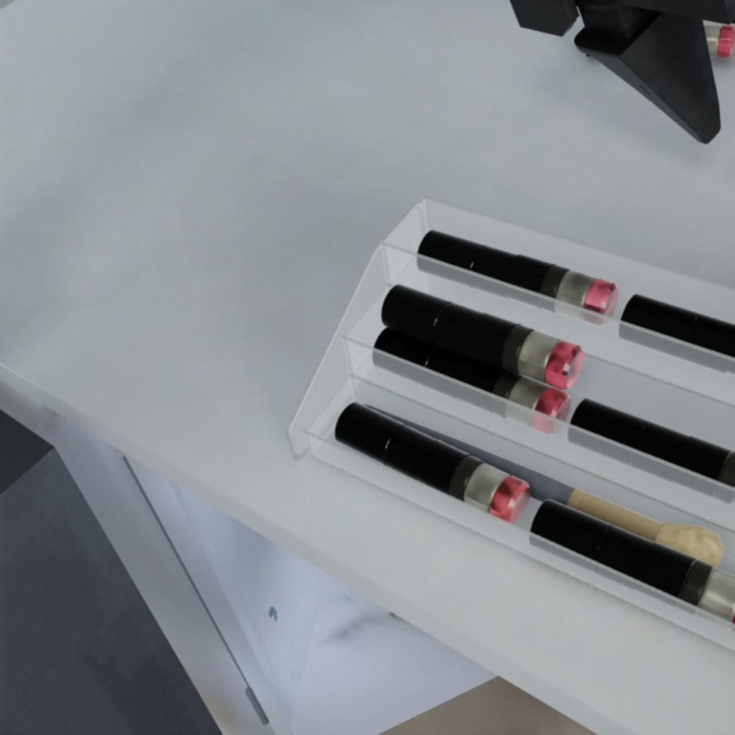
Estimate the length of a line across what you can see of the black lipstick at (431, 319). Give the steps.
Physical size ≈ 1.8 cm
Edge pixels: (424, 340), (439, 297)
Apparent size = sqrt((439 - 424)^2 + (340 - 297)^2) = 46 px
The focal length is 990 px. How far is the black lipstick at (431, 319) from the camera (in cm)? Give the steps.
Depth = focal length * physical size / apparent size = 990 * 1.8 / 46 = 38.7 cm
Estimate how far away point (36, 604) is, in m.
0.471
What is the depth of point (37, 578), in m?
0.464
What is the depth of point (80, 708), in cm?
53.1
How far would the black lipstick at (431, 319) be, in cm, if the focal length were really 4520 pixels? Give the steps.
Depth = focal length * physical size / apparent size = 4520 * 1.8 / 46 = 176.9 cm
